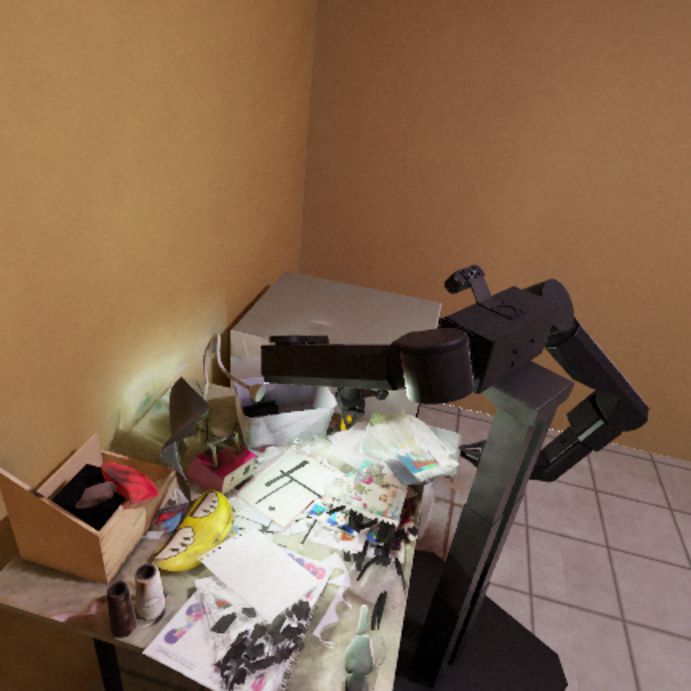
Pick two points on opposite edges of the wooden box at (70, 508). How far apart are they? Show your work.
Actual size ≈ 27.9 cm
Endpoints: (44, 565), (99, 446)
Size in the image = √((99 - 44)² + (565 - 446)²) = 131 px
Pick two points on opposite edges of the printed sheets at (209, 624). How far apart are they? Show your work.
Actual size ≈ 17.0 cm
Endpoints: (183, 674), (230, 587)
Size in the image = √((230 - 183)² + (674 - 587)²) = 99 px
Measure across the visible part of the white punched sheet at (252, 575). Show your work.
Actual size ≈ 12.8 cm
Endpoints: (236, 594), (278, 548)
Size in the image = √((278 - 236)² + (594 - 548)²) = 62 px
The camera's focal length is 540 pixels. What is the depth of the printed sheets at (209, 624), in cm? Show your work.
Depth = focal length · actual size / size in the image = 540 · 17.0 / 99 = 92.7 cm
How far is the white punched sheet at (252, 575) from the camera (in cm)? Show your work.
Depth = focal length · actual size / size in the image = 540 · 12.8 / 62 = 111.5 cm
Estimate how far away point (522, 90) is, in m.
2.23
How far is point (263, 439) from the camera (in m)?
1.44
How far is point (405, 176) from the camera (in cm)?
251.0
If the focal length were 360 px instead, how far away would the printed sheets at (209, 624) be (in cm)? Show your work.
Depth = focal length · actual size / size in the image = 360 · 17.0 / 99 = 61.8 cm
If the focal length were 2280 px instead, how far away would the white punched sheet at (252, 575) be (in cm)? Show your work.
Depth = focal length · actual size / size in the image = 2280 · 12.8 / 62 = 470.7 cm
